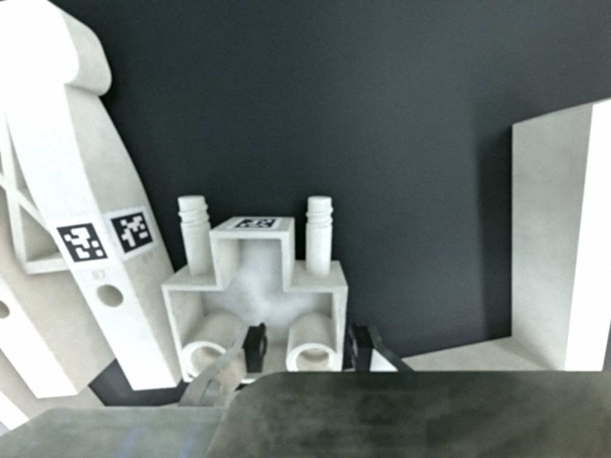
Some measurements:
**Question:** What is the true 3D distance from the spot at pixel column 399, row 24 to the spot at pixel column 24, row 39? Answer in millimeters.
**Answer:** About 166 millimetres.

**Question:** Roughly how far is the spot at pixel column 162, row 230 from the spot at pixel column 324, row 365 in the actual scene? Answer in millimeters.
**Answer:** About 138 millimetres.

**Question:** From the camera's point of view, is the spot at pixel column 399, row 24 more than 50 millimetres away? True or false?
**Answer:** True.

